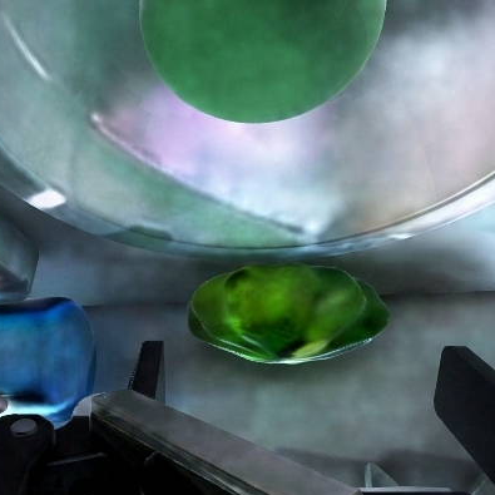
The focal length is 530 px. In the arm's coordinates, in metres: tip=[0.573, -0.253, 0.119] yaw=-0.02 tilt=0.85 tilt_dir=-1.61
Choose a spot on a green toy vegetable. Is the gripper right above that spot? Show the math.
Green toy vegetable: pixel (278, 323)
Going straight down, the gripper lands at: (286, 183)
Error right in the picture ≈ -0.003 m
Error up in the picture ≈ -0.013 m
Picture right, in the arm's axes = (cos(yaw), sin(yaw)) = (cos(-0.02), sin(-0.02)) = (1.000, -0.020)
Picture up, in the arm's axes = (-sin(yaw), cos(yaw)) = (0.020, 1.000)
Move = error right × picture right + error up × picture up = -0.003 × (1.000, -0.020) + (-0.013) × (0.020, 1.000) = (-0.003, -0.013) m
Target = tip + move = (0.573, -0.253) + (-0.003, -0.013) = (0.570, -0.266) m
Distance to move = √((-0.003)² + (-0.013)²) = 0.013 m
Lined up (within 0.02 m)? 0.013 < 0.02, so yes
